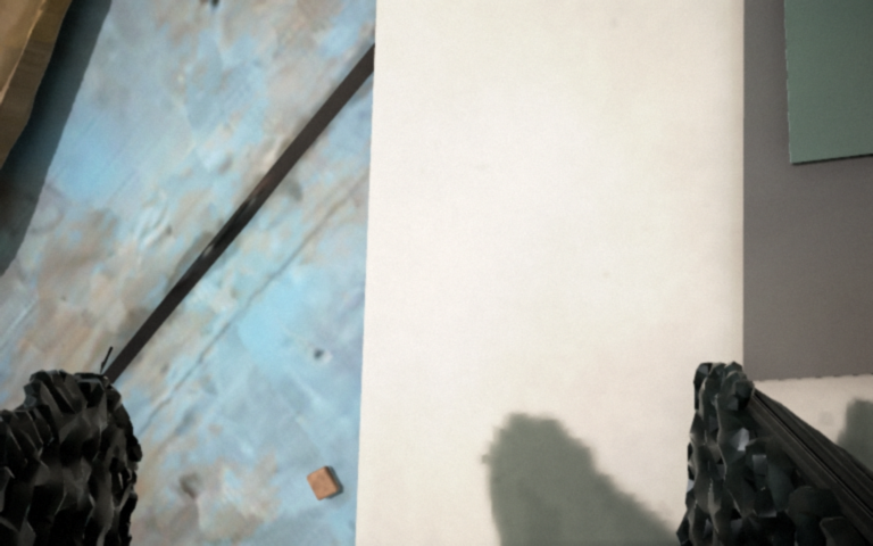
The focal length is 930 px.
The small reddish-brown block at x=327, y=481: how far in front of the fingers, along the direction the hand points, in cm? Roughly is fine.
9 centimetres
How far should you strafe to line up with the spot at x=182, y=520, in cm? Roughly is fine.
Left 7 centimetres
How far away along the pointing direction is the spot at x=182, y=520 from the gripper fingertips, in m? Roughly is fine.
0.10 metres
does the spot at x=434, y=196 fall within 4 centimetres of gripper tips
No
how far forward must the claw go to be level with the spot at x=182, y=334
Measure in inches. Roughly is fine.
5 inches
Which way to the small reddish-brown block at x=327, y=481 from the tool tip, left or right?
Left
